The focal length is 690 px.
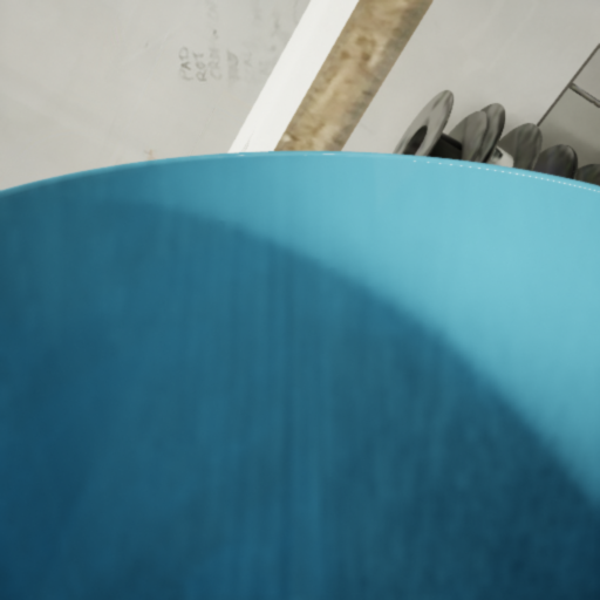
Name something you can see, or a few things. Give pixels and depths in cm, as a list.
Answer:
- filament spool (523, 140): 107.1 cm

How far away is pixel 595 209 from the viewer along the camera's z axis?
7.6 cm

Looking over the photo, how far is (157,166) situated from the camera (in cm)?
8.5

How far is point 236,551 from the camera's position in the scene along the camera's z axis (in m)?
0.106

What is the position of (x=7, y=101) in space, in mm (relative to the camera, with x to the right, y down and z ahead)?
(-541, -368, 1282)

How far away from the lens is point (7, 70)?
4.115 ft

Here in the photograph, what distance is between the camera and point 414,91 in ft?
4.068

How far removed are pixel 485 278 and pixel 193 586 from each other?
0.204 feet

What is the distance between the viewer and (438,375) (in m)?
0.094

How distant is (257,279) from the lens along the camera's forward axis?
9.4 cm

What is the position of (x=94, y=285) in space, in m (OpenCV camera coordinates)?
(-0.025, -0.002, 0.083)

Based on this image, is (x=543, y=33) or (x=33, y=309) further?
(x=543, y=33)

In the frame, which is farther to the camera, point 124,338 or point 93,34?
point 93,34

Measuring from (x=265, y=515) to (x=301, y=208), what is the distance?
0.155 ft

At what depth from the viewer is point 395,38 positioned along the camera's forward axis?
0.135 metres

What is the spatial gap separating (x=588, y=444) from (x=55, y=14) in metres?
1.317

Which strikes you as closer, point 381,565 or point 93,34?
point 381,565
